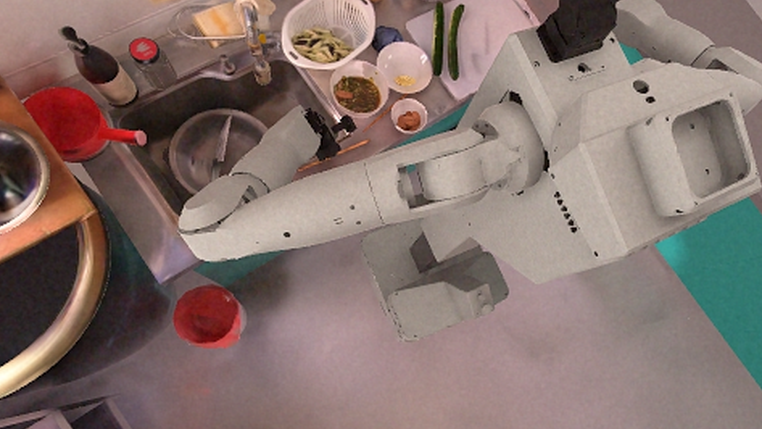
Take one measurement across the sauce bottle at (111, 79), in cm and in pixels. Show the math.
Actual span ≈ 18.5 cm
Edges: (86, 55), (135, 103)
Apparent span = √((135 − 86)² + (103 − 55)²) = 69 px
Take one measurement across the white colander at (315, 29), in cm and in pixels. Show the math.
Actual span ≈ 28.2 cm
Edges: (280, 29), (375, 29)
Apparent span = 375 − 280 = 95 px
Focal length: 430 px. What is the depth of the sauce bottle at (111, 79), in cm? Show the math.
Distance = focal length × actual span ÷ apparent span = 430 × 18.5 ÷ 69 = 115.3 cm
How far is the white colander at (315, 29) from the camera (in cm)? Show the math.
Distance = focal length × actual span ÷ apparent span = 430 × 28.2 ÷ 95 = 127.6 cm
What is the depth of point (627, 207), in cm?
55.1
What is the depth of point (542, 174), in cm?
72.1
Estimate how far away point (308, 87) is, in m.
1.379
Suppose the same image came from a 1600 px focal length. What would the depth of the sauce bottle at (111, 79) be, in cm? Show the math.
Distance = focal length × actual span ÷ apparent span = 1600 × 18.5 ÷ 69 = 429.0 cm
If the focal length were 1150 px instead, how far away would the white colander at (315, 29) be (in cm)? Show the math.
Distance = focal length × actual span ÷ apparent span = 1150 × 28.2 ÷ 95 = 341.4 cm
